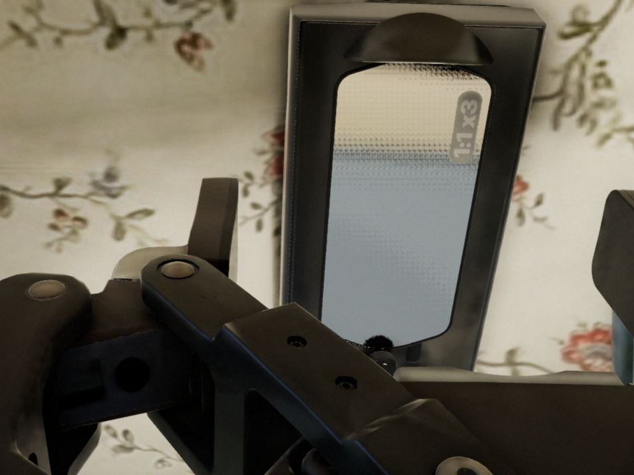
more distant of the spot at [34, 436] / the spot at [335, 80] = spot at [335, 80]
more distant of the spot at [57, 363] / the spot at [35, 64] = spot at [35, 64]
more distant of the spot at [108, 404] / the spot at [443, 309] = spot at [443, 309]
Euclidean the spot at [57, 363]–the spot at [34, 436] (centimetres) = 1.7
